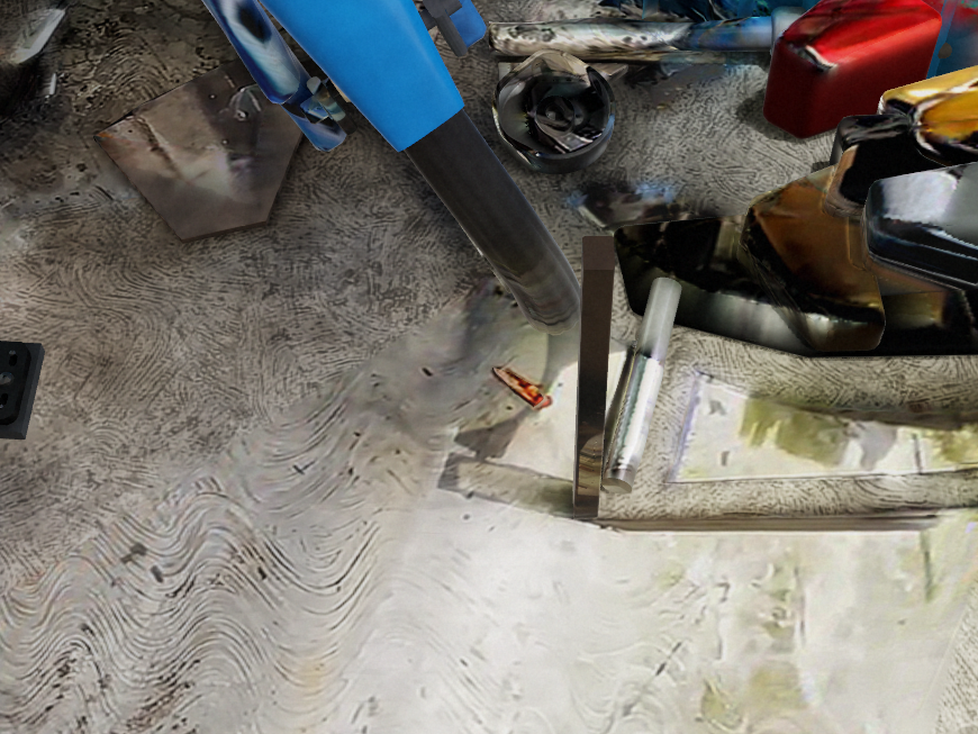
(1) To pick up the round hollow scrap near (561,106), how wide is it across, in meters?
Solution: 0.12
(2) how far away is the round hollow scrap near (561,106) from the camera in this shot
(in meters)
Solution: 1.62
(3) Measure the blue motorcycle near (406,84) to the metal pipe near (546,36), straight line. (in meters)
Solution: 0.63
